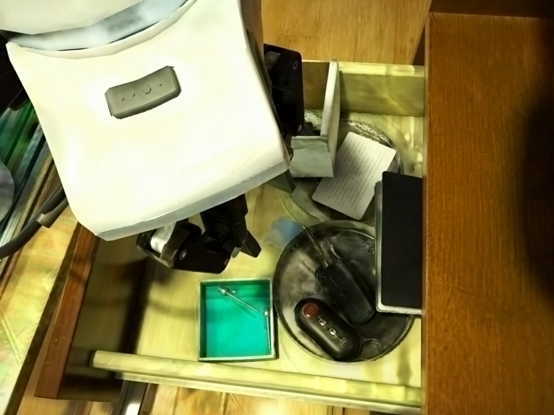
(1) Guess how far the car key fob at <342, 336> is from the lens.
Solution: Roughly 0.432 m from the viewpoint.
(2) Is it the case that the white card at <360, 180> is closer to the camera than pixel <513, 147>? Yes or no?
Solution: No.
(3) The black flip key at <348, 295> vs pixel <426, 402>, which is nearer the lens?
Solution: Pixel <426, 402> is closer.
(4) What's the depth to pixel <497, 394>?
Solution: 0.314 m or so.
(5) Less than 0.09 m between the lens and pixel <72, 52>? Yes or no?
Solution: No.
